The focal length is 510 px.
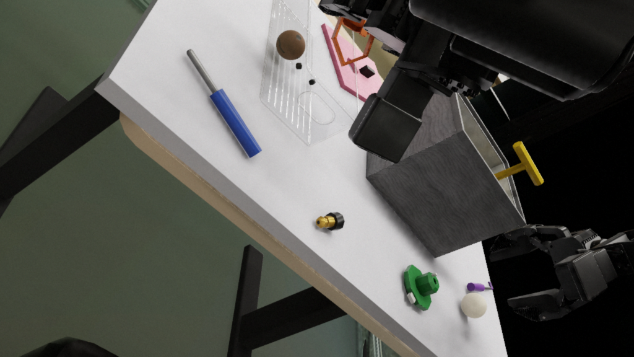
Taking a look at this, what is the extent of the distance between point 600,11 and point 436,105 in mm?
486

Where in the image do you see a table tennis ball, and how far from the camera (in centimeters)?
(473, 306), 79.6 centimeters

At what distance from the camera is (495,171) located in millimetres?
845

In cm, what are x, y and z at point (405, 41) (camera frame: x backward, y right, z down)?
(-44.7, 7.8, -12.0)

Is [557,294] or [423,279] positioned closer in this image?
[423,279]

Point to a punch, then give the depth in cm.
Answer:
(236,124), 48.6 cm

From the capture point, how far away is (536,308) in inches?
30.28

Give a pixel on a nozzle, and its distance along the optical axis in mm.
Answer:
(338, 221), 556 mm

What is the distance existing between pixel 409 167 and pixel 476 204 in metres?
0.12

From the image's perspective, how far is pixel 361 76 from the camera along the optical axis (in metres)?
0.87

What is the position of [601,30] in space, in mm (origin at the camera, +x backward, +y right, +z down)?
(-249, 139, -72)

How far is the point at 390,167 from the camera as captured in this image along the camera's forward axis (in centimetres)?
70.2

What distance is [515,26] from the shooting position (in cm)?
26.5

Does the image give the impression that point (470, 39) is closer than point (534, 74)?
Yes

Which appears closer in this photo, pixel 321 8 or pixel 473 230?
pixel 321 8

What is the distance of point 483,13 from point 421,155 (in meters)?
0.42

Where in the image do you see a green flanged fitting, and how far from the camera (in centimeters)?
[414,283], 67.5 centimeters

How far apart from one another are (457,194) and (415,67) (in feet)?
1.18

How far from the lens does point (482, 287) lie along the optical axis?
0.91 meters

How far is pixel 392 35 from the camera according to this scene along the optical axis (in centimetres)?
44.4

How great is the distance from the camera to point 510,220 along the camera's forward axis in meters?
0.74
